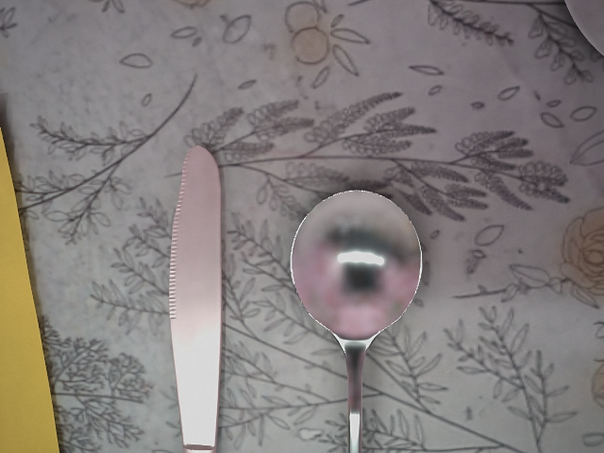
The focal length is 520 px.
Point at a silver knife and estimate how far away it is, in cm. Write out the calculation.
Position in the image: (197, 225)
Edges: (169, 299), (222, 299)
Apparent span = 222 - 169 = 53 px
True span ~ 1.7 cm
Distance = focal length * true span / apparent span = 520 * 1.7 / 53 = 16.7 cm
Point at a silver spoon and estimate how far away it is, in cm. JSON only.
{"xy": [367, 247], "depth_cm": 15.1}
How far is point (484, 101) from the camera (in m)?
0.15
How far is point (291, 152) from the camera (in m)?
0.15
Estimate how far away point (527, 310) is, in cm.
15.3
